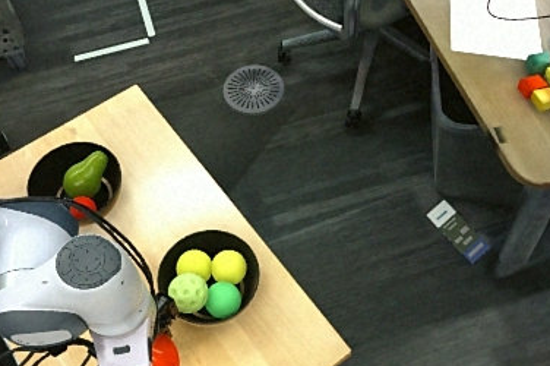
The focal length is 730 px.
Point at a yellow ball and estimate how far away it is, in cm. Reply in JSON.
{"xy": [227, 268], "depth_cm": 120.7}
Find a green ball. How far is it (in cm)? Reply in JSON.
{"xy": [224, 299], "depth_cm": 118.1}
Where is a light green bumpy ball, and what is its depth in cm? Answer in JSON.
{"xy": [183, 284], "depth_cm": 116.6}
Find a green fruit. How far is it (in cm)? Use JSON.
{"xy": [76, 182], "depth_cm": 130.2}
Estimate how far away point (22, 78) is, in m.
2.67
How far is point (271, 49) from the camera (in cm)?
269.0
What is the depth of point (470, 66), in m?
1.69
